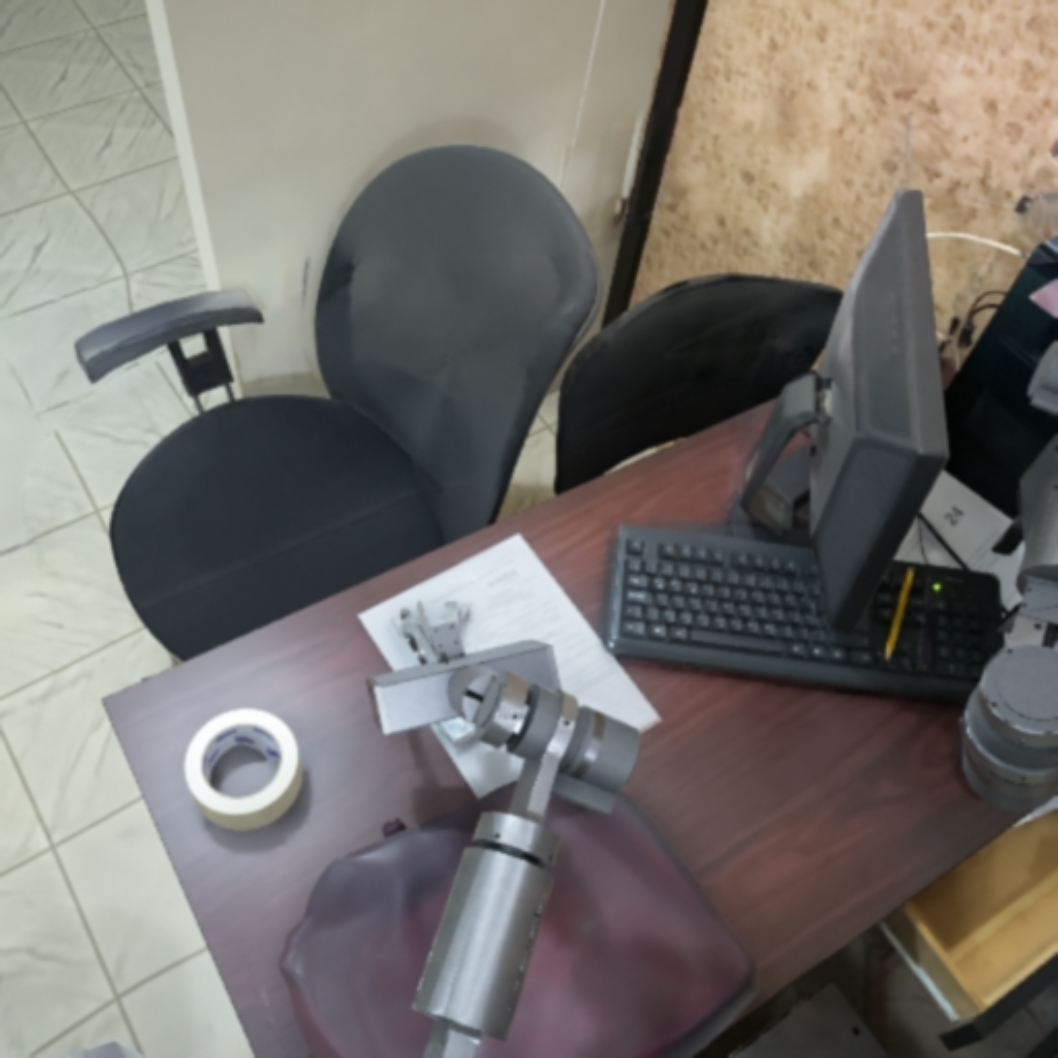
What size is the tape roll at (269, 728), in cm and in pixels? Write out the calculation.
Physical size ≈ 11.0 cm
Opposite edges: (192, 795), (297, 742)
Size in the image = √((297 − 192)² + (795 − 742)²) = 118 px
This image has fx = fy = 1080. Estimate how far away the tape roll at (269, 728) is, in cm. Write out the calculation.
Depth = focal length × physical size / size in the image = 1080 × 11.0 / 118 = 100.7 cm
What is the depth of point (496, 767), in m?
1.139
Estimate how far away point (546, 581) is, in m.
1.270
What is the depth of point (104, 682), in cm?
194.1
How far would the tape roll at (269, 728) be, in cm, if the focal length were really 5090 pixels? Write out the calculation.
Depth = focal length × physical size / size in the image = 5090 × 11.0 / 118 = 474.5 cm
